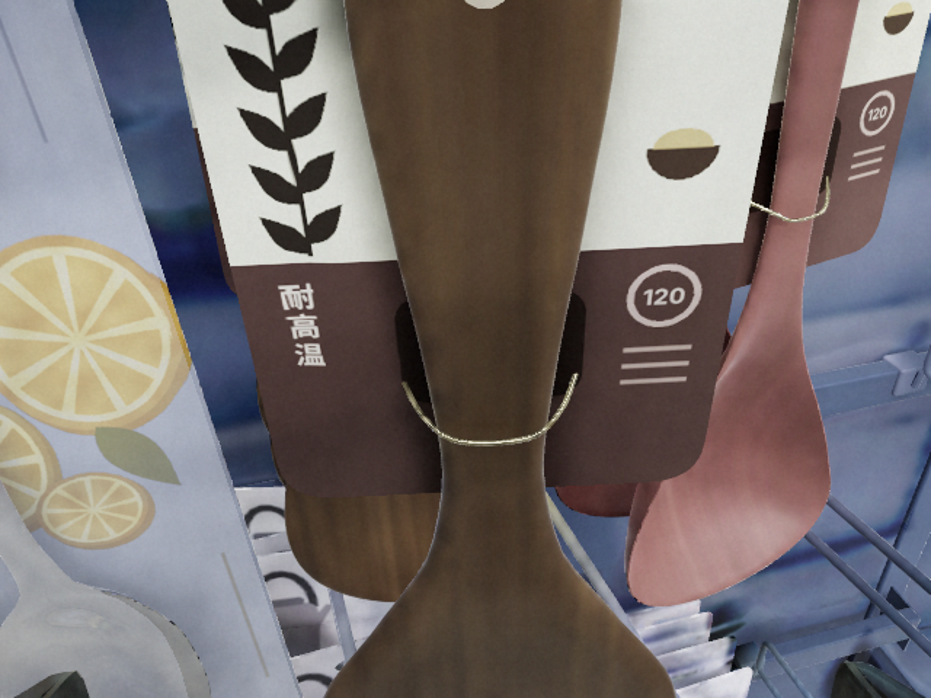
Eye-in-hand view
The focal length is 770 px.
Question: Can you tell how far the point at column 581, row 316 is from the camera? I need it in cm. Return JSON.
Answer: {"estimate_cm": 11}

Question: Is the point at column 581, row 316 right of the gripper or left of it? Return JSON.
Answer: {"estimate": "right"}

Question: In this image, is the point at column 729, row 111 less than 17 cm from the tips of the fingers? Return JSON.
Answer: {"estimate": true}

Question: To grab the point at column 168, row 277, do I steer left or right? Return JSON.
Answer: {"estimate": "left"}

Question: Vertical misalignment, gripper frame, to the point at column 581, row 316: how much and which way? I need it in cm. Return JSON. Use signs: + is up.
Answer: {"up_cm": 4}

